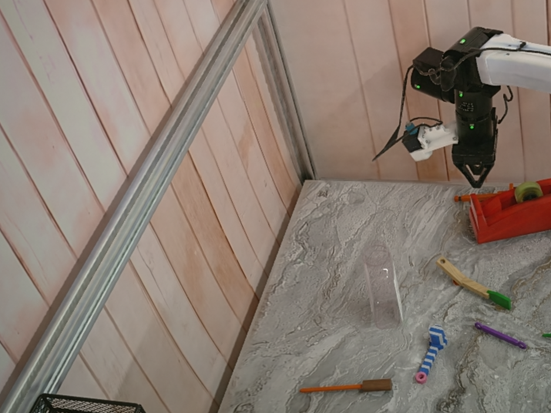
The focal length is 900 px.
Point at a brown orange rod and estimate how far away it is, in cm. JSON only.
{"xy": [374, 386], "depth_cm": 125.1}
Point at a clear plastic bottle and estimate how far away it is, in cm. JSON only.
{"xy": [391, 314], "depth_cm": 131.1}
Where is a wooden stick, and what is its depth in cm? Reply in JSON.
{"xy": [483, 290], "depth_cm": 134.1}
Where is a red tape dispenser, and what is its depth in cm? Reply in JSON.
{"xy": [539, 216], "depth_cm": 141.0}
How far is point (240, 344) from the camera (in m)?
1.42
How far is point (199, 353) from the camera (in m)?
1.31
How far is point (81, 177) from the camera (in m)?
1.03
